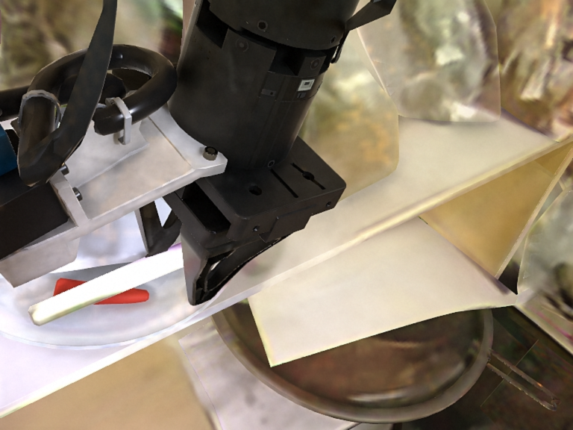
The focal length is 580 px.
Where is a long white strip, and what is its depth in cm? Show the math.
Location: (55, 310)
Opposite edges: (102, 274), (112, 296)
Size in pixels = sqrt((112 - 102)^2 + (296 - 274)^2) = 24 px
True size ≈ 1.5 cm
Depth = focal length * true size / size in pixels = 580 * 1.5 / 24 = 36.2 cm
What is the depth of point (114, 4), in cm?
19.4
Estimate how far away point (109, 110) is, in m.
0.200
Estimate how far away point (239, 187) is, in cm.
22.8
